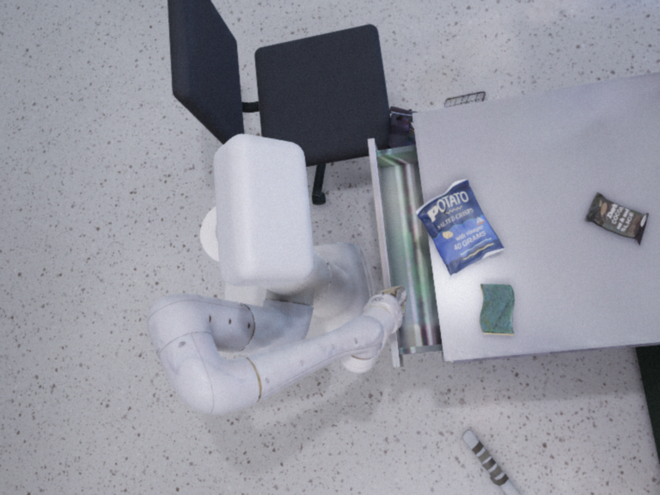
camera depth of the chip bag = 1.27 meters
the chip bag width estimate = 0.13 meters
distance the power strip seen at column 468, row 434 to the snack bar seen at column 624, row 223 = 1.05 meters
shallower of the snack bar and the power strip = the snack bar
